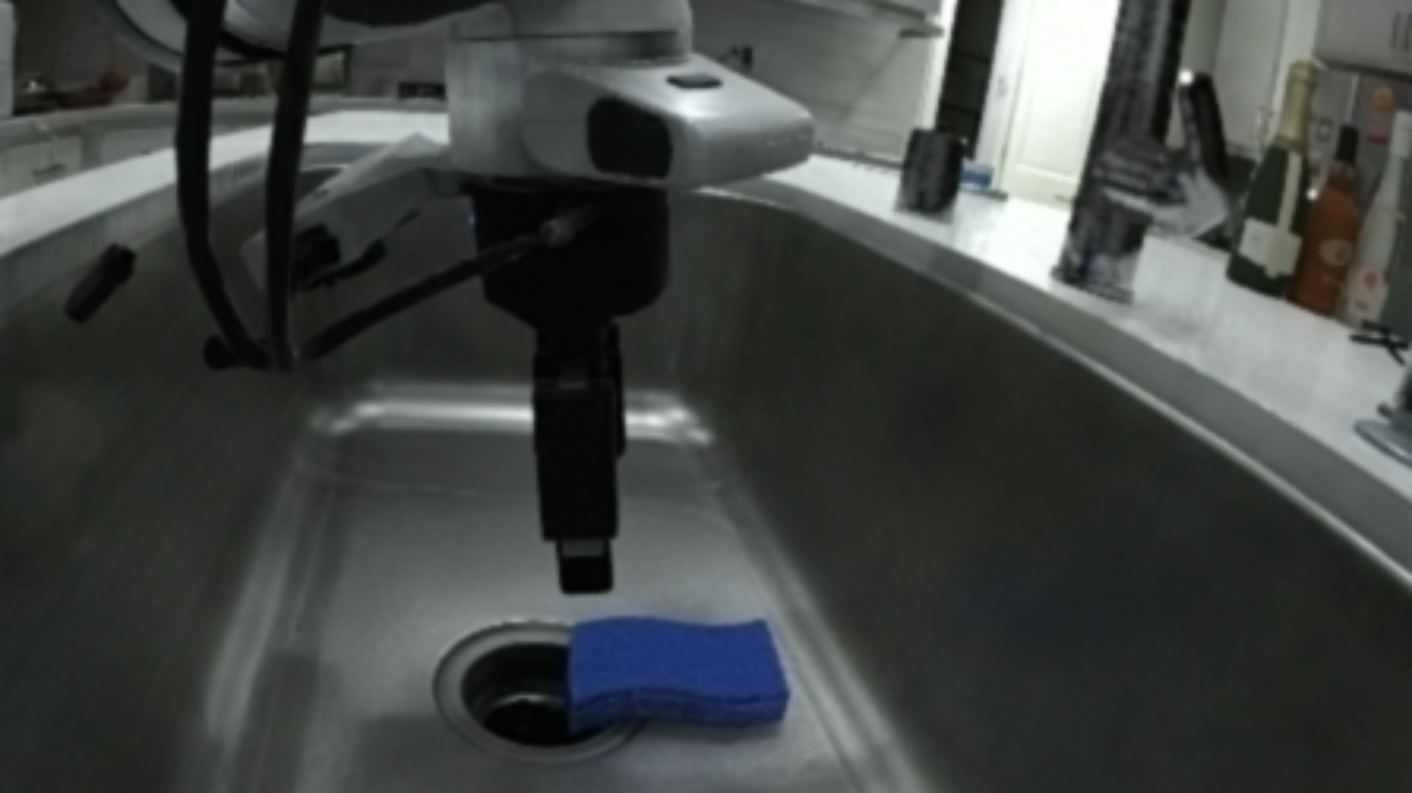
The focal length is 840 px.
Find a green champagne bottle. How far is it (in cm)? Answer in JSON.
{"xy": [1268, 260], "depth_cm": 81.4}
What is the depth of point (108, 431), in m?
0.284
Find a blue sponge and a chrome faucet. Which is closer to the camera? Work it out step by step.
Blue sponge: at (740, 690), depth ≈ 41.5 cm
Chrome faucet: at (1132, 156), depth ≈ 33.6 cm
Comparison: 33.6 < 41.5
Answer: chrome faucet
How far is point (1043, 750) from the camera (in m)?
0.325
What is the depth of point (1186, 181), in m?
0.306
